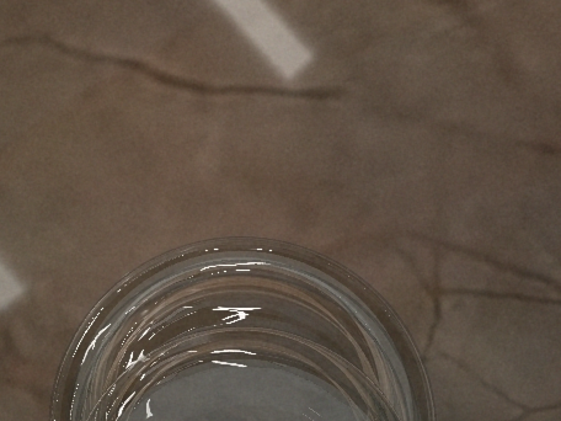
Operator: How far away does pixel x=401, y=314 sit from the point where this was shot?
a. 0.136 m
b. 0.077 m
c. 0.241 m
d. 0.044 m
Robot: a
Operator: Work out how far pixel x=198, y=4 is from the camera's viewpoint.
a. 0.132 m
b. 0.211 m
c. 0.083 m
Robot: a
Operator: How far is it from pixel x=489, y=30 over to pixel x=522, y=289?
a. 0.050 m
b. 0.082 m
c. 0.030 m
d. 0.135 m
Robot: b
